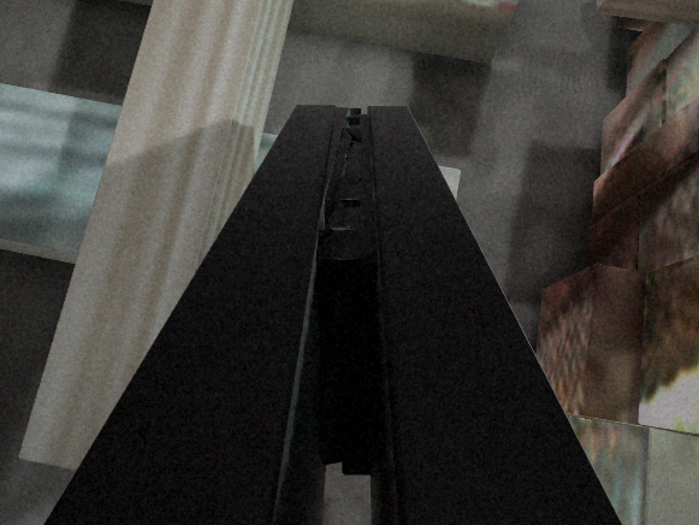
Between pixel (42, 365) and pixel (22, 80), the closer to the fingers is pixel (42, 365).
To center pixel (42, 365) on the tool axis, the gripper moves 8.0 centimeters to the left and 5.4 centimeters down.
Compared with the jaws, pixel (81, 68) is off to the left.
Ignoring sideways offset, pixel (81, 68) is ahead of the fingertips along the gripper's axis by 7.6 centimeters.
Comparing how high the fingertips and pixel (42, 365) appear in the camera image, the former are higher.
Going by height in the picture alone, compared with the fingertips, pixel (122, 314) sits lower.
